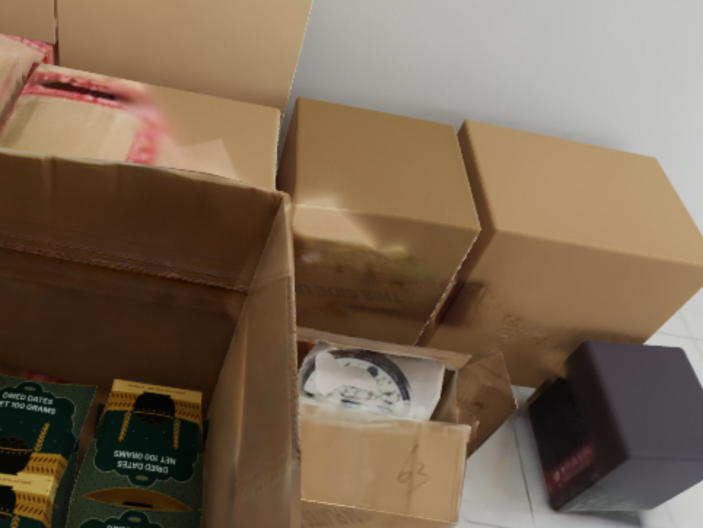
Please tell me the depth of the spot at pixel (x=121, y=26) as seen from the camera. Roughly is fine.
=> 1.3 meters
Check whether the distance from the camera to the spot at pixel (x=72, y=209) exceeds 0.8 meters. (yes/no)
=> no
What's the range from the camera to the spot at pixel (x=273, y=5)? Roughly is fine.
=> 1.3 meters
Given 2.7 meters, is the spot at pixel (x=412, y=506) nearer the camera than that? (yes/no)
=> yes
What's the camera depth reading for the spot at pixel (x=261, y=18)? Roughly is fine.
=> 1.4 meters
